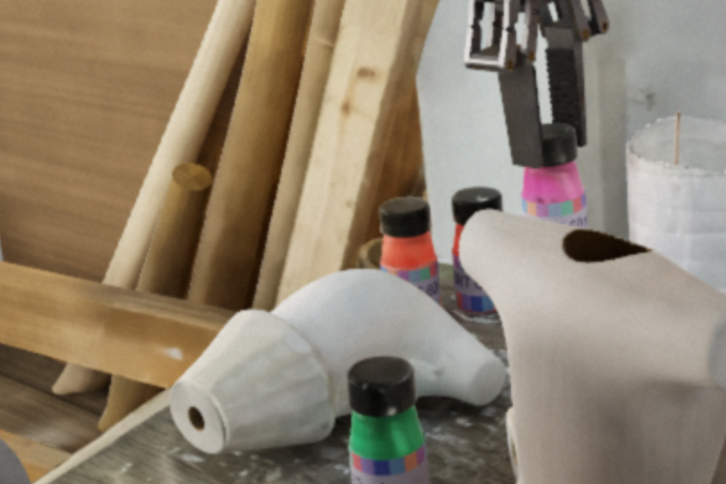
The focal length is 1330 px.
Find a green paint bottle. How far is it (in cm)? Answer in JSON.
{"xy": [402, 474], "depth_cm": 68.2}
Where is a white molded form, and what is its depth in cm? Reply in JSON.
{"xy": [610, 388], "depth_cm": 52.8}
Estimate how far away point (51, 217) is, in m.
1.886
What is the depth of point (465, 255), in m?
0.606
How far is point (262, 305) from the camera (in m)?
1.425
